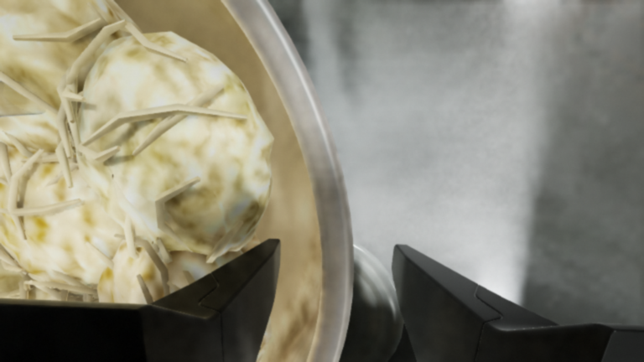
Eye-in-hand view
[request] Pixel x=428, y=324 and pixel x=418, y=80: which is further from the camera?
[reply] pixel x=418, y=80
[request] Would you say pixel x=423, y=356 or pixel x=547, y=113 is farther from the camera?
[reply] pixel x=547, y=113
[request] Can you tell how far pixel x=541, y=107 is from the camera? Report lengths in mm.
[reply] 137
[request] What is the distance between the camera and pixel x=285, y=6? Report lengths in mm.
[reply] 148
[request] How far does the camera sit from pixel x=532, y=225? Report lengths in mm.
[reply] 151
